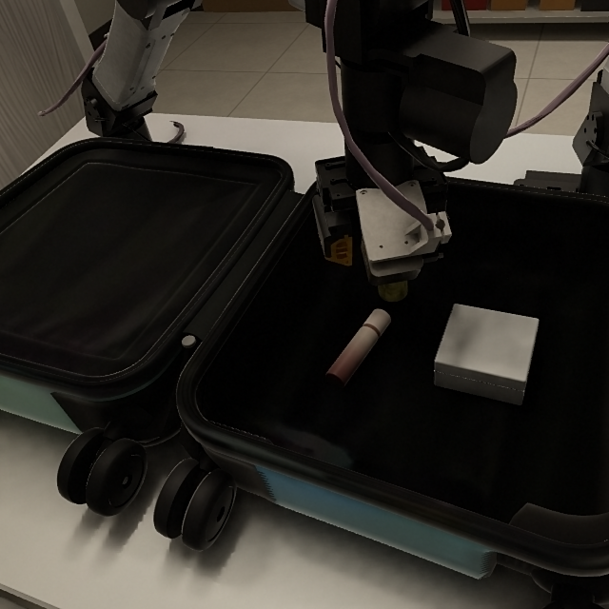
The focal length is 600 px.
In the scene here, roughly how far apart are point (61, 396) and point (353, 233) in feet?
1.154

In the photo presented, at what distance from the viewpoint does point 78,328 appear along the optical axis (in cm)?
51.2

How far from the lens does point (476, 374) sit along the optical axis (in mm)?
486

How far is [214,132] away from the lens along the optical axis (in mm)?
923

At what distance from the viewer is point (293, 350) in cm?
57.7

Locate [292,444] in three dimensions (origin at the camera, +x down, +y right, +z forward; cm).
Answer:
(11.8, -1.0, 50.0)

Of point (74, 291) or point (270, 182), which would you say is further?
point (270, 182)

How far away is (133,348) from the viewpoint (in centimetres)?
48.2

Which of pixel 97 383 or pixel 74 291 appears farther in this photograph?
pixel 74 291

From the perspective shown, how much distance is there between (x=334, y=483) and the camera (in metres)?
0.373

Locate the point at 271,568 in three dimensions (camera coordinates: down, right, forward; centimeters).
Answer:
(19.3, -2.4, 43.7)

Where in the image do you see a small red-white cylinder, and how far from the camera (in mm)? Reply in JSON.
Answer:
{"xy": [334, 376], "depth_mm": 521}

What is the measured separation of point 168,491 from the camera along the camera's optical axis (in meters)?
0.424

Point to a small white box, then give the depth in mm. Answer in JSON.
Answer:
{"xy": [494, 346], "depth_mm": 497}

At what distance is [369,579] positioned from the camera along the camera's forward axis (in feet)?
1.383

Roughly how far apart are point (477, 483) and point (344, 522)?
0.356 ft

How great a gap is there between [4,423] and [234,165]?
1.169 feet

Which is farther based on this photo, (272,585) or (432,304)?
(432,304)

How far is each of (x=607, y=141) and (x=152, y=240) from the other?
439 millimetres
